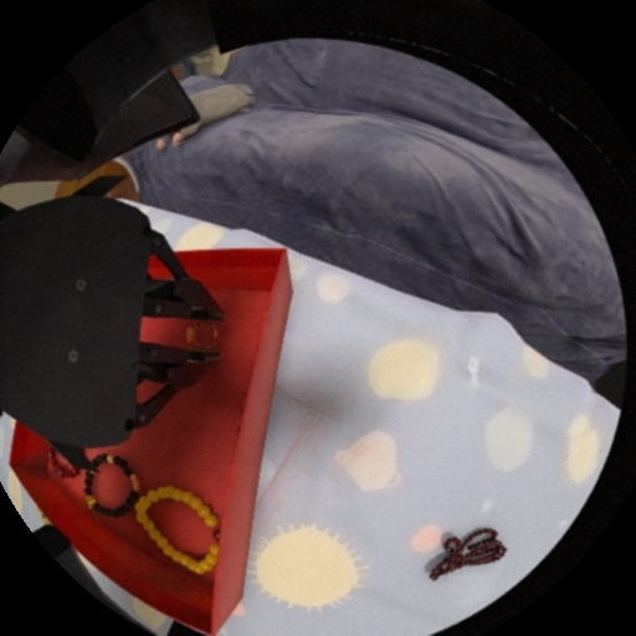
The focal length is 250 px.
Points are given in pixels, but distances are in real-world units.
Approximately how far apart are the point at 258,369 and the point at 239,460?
4.7cm

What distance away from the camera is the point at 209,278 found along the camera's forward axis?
19.6cm

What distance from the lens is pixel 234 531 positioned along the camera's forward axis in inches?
3.22

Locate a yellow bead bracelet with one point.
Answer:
(142,517)

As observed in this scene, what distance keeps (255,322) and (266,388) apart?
0.064 meters

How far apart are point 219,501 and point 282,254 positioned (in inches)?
6.64

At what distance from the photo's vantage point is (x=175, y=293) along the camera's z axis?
0.100 metres

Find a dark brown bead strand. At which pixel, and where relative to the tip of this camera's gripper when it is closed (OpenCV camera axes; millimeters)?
(450, 562), offset (155, 130, -82)

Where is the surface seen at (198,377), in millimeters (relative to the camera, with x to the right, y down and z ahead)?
(-67, 33, 123)

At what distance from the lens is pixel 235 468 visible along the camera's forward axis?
9.0 cm

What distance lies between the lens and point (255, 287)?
0.200m

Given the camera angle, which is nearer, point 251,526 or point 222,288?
point 251,526

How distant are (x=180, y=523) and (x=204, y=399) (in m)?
0.094

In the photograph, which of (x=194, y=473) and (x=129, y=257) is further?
(x=194, y=473)

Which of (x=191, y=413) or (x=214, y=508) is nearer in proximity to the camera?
(x=214, y=508)

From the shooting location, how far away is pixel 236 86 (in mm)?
727

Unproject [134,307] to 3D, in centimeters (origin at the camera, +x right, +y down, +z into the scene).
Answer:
(-5.5, -0.3, 6.0)

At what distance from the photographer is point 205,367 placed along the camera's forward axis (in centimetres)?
13.3

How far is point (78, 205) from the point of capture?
1.34 inches
